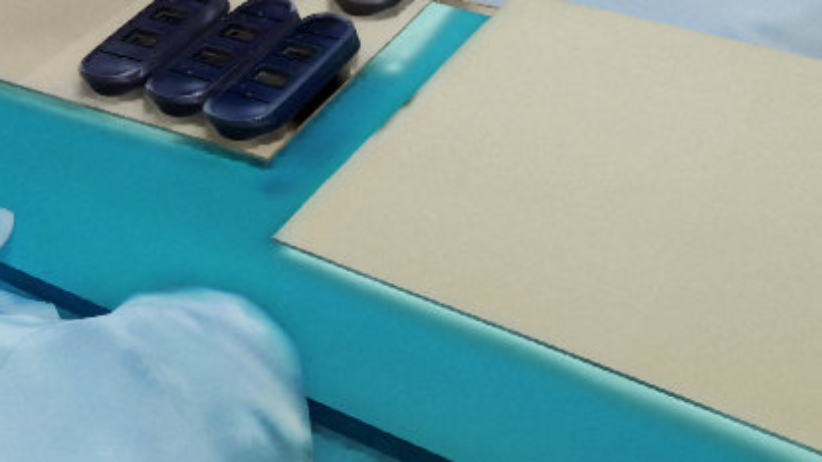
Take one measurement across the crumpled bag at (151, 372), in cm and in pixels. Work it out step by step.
True span: about 13.4 cm
Edge pixels: (26, 338), (308, 415)
Span in pixels = sqrt((308 - 26)^2 + (415 - 338)^2) = 292 px
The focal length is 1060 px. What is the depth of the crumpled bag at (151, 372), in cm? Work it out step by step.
Depth = focal length * true span / span in pixels = 1060 * 13.4 / 292 = 48.6 cm
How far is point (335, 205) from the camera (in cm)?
62.9
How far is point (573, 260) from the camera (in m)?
0.583
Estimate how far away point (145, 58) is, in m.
0.731
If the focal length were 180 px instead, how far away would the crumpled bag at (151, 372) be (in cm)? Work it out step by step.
Depth = focal length * true span / span in pixels = 180 * 13.4 / 292 = 8.3 cm
